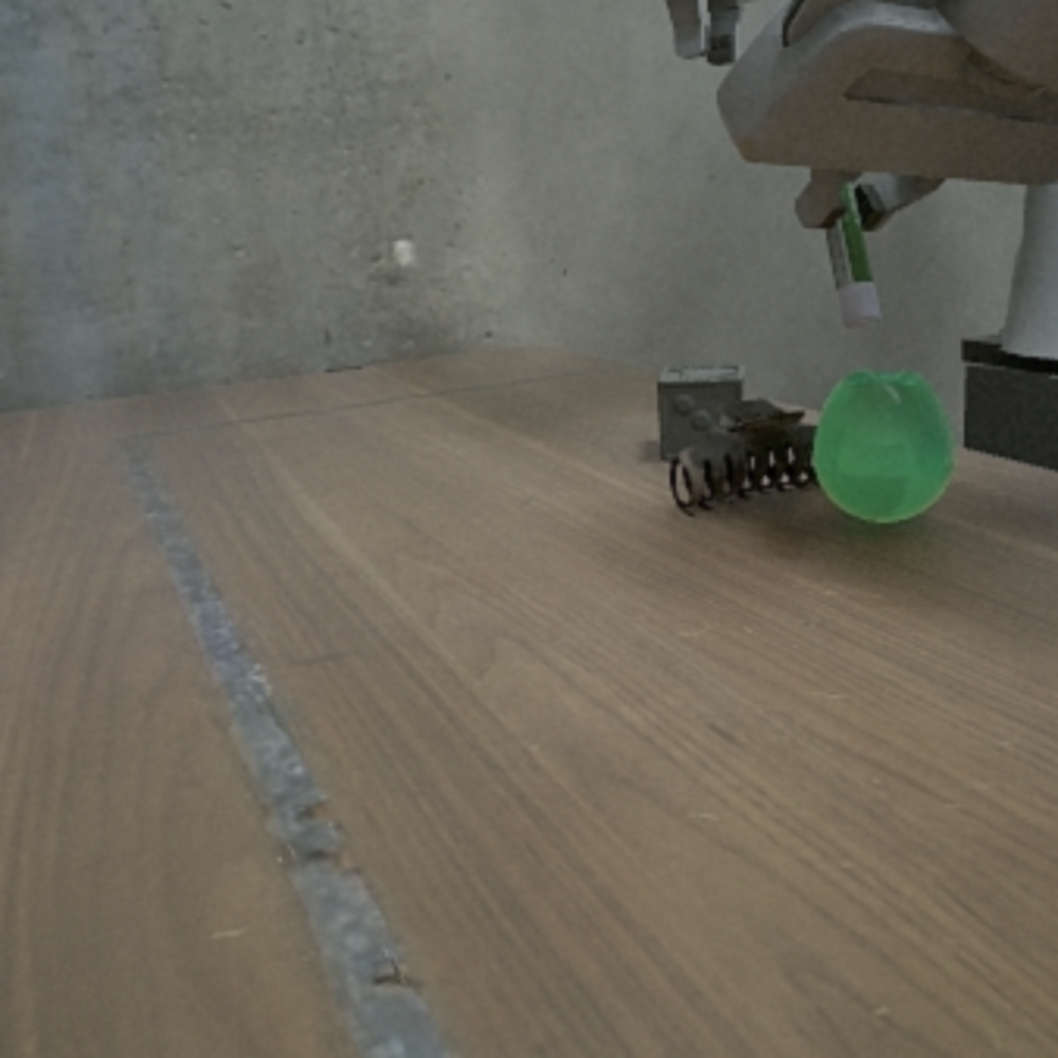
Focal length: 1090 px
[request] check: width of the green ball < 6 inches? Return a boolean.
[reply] true
